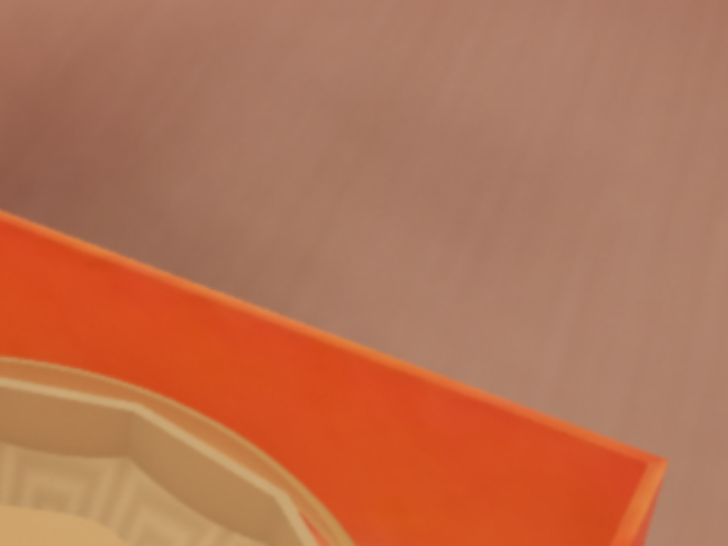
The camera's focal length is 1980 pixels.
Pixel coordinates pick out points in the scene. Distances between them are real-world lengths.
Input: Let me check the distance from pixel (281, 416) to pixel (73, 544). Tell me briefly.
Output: The Euclidean distance from pixel (281, 416) to pixel (73, 544) measures 5.1 cm.
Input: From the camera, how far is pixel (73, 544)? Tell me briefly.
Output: The depth of pixel (73, 544) is 25.9 cm.
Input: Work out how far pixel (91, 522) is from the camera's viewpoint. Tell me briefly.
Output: The z-distance from the camera to pixel (91, 522) is 26.4 cm.
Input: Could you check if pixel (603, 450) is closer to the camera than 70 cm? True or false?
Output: True.
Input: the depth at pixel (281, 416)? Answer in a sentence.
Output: Seen from the camera, pixel (281, 416) lies at a depth of 30.1 cm.
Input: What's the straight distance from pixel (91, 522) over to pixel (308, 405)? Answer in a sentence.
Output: Taking depth into account, pixel (91, 522) and pixel (308, 405) are 4.6 cm apart.
